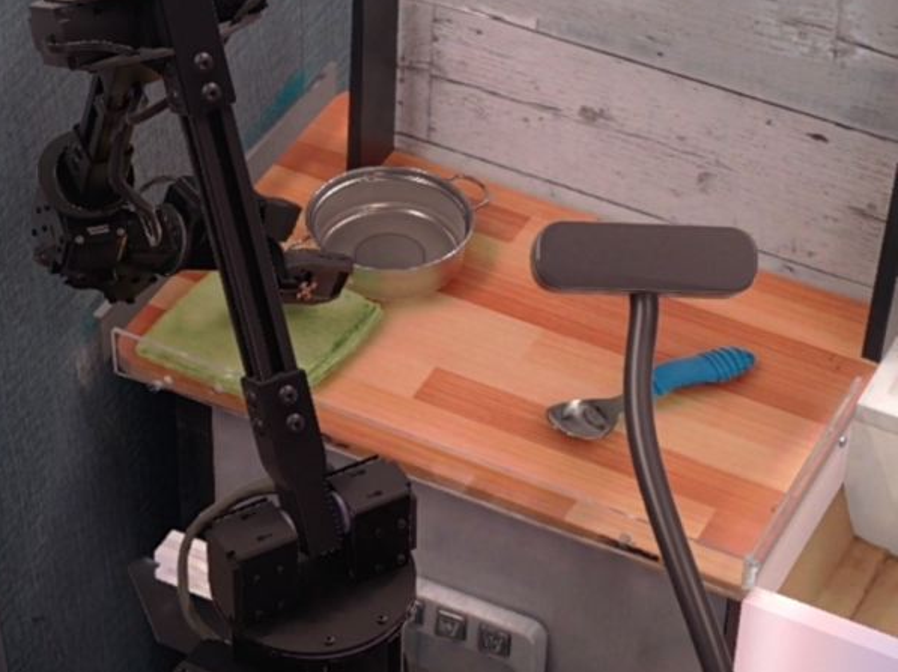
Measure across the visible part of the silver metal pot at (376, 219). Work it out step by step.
True size: about 9.8 cm
Edges: (315, 192), (463, 257)
Size in pixels = sqrt((463 - 315)^2 + (257 - 192)^2) = 162 px
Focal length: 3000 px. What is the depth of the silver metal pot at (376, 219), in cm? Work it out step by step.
Depth = focal length * true size / size in pixels = 3000 * 9.8 / 162 = 181.5 cm
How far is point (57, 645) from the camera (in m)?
1.823
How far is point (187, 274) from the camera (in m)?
1.761
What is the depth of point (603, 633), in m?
1.671
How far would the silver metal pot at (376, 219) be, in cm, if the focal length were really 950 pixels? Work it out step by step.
Depth = focal length * true size / size in pixels = 950 * 9.8 / 162 = 57.5 cm
